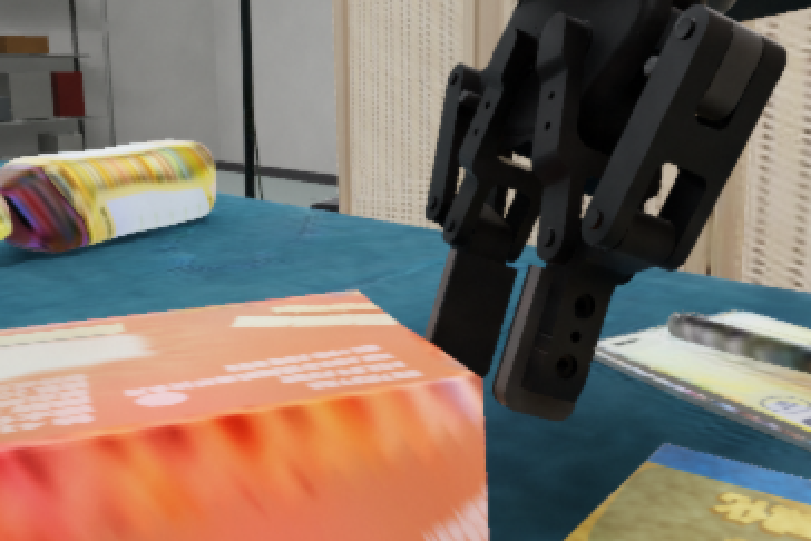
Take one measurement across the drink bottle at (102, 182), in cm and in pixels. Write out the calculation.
Real size ≈ 6.3 cm
Endpoints: (99, 149), (109, 238)
Apparent size = √((109 - 99)² + (238 - 149)²) = 90 px
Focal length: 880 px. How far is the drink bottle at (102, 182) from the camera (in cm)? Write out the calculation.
Depth = focal length · real size / apparent size = 880 · 6.3 / 90 = 61.6 cm
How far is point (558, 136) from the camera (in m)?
0.225
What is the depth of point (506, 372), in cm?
22.6
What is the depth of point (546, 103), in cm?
23.5
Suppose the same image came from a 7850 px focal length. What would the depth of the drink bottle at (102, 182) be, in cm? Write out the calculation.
Depth = focal length · real size / apparent size = 7850 · 6.3 / 90 = 549.5 cm
